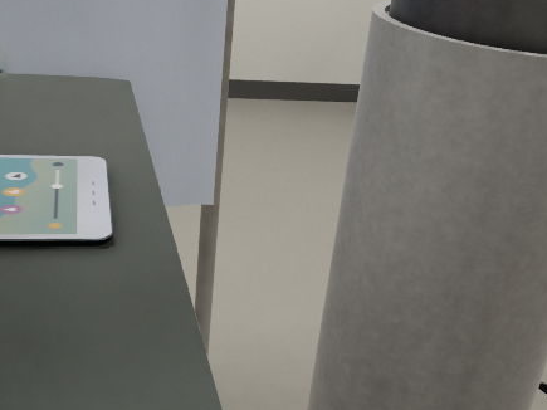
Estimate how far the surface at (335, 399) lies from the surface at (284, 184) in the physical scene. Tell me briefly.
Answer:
About 206.8 cm, straight-line.
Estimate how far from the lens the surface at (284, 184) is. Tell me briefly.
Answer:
Around 257.7 cm.
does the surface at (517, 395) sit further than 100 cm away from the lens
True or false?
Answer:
False
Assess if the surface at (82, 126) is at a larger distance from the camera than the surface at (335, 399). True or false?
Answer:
True
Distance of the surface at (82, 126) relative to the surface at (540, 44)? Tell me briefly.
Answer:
Looks like 37.5 cm.
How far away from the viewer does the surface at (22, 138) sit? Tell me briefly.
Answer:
Around 59.3 cm.
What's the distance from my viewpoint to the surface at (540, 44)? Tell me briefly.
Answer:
I'd estimate 39.5 cm.
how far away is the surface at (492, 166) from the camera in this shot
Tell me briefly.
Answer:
Its depth is about 41.1 cm.
